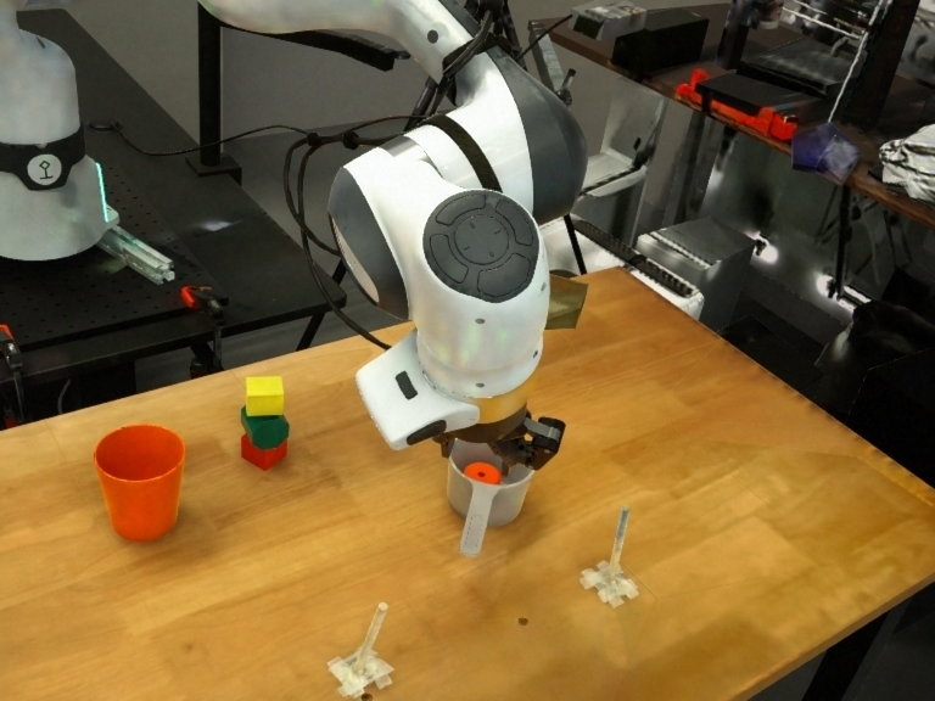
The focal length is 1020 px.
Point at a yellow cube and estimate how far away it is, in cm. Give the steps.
Pixel: (269, 391)
Endpoints: (245, 396), (283, 396)
Size in pixels = 283 − 245 = 38 px
Physical size ≈ 3.5 cm
Distance from the camera = focal length × physical size ÷ size in pixels = 1020 × 3.5 ÷ 38 = 93.9 cm
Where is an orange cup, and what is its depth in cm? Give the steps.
Pixel: (134, 458)
Endpoints: (131, 424), (162, 536)
Size in pixels = √((162 − 131)² + (536 − 424)²) = 116 px
Physical size ≈ 10.4 cm
Distance from the camera = focal length × physical size ÷ size in pixels = 1020 × 10.4 ÷ 116 = 91.4 cm
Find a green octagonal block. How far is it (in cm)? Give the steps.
Pixel: (259, 435)
Endpoints: (242, 425), (288, 435)
Size in pixels = √((288 − 242)² + (435 − 425)²) = 47 px
Physical size ≈ 4.6 cm
Distance from the camera = focal length × physical size ÷ size in pixels = 1020 × 4.6 ÷ 47 = 99.8 cm
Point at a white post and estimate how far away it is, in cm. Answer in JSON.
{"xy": [357, 677], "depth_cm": 82.4}
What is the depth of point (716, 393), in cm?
123.0
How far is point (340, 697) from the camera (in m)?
0.81
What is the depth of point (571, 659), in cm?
87.3
